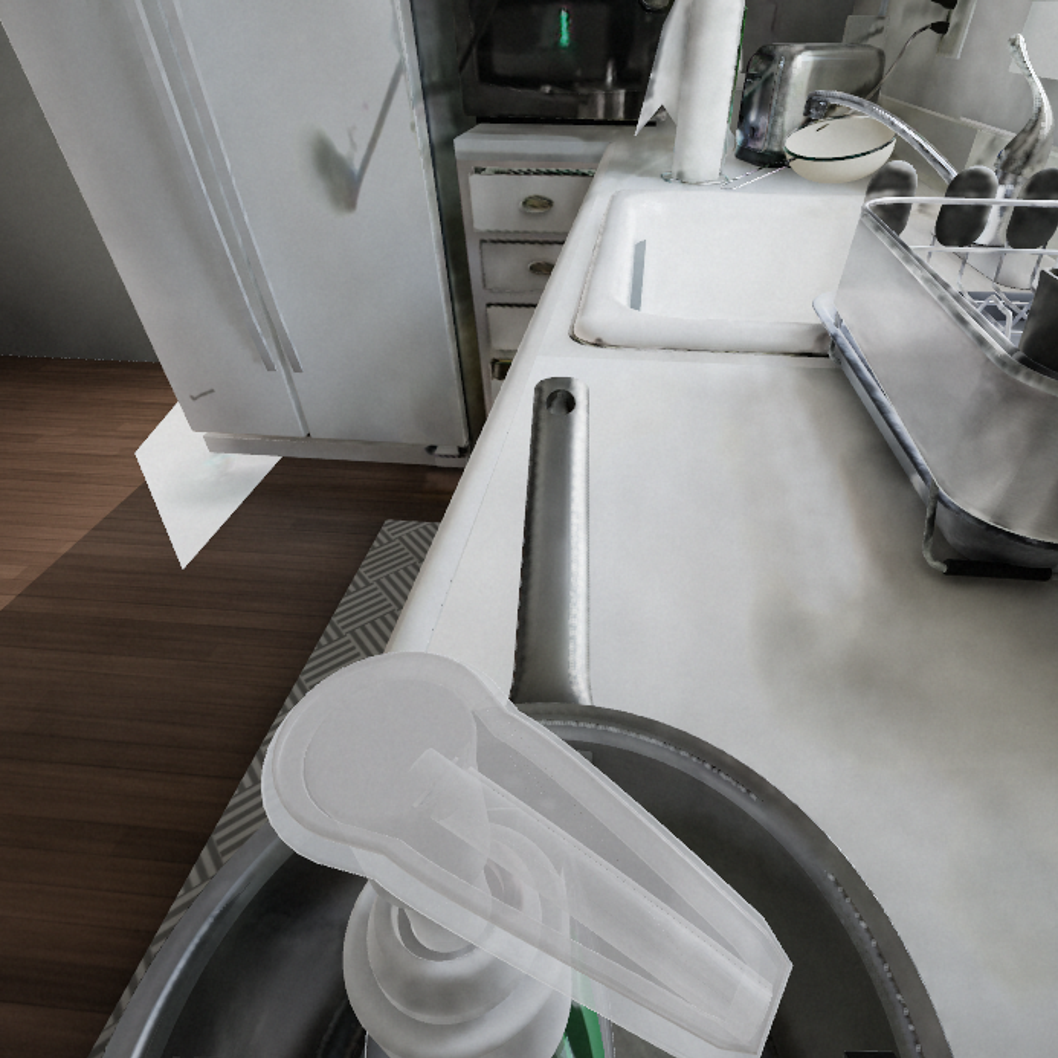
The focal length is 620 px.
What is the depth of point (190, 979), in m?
0.127
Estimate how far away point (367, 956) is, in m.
0.073
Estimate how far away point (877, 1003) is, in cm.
12.8
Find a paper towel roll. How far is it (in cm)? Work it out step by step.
Pixel: (692, 31)
Endpoints: (648, 80), (731, 93)
Size in pixels = sqrt((731 - 648)^2 + (93 - 80)^2) = 84 px
Physical size: about 14.5 cm
Distance = focal length * physical size / size in pixels = 620 * 14.5 / 84 = 107.0 cm
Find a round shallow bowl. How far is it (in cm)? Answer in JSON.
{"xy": [861, 136], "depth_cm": 117.6}
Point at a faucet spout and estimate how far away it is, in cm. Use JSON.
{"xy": [867, 107], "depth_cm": 71.0}
